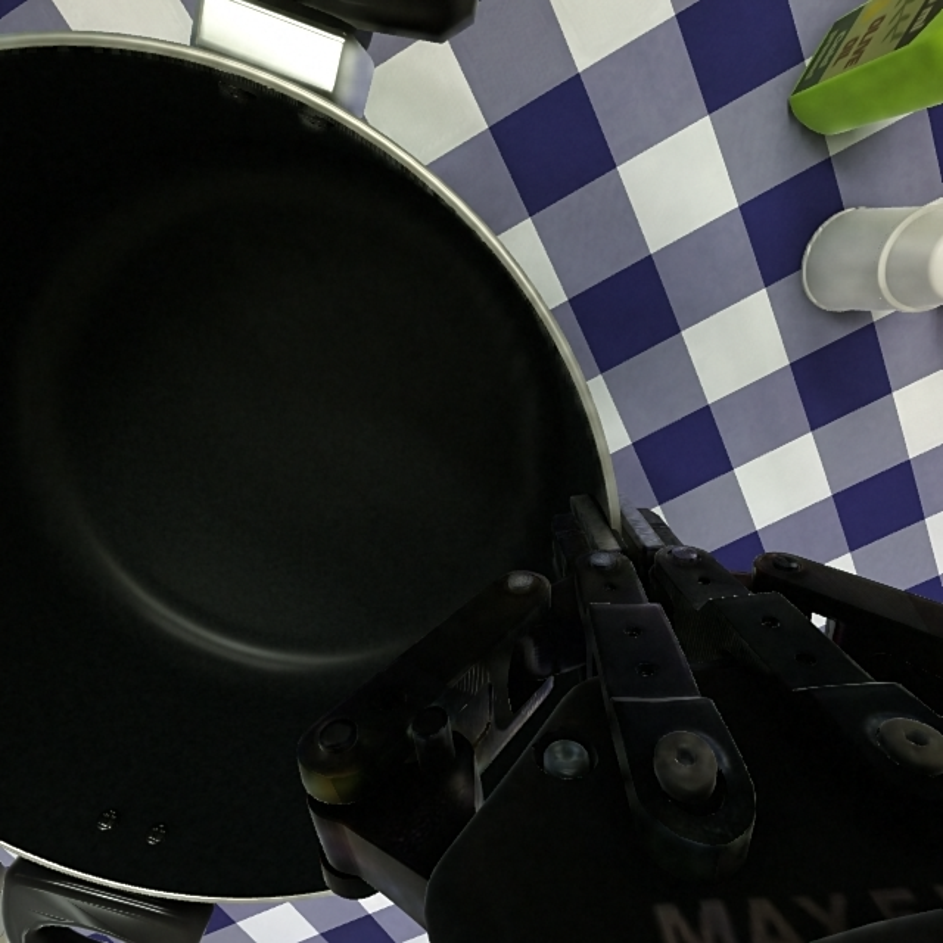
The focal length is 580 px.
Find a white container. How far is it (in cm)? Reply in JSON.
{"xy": [837, 257], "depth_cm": 25.0}
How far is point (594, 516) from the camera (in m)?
0.145
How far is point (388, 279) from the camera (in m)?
0.220
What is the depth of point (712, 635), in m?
0.098
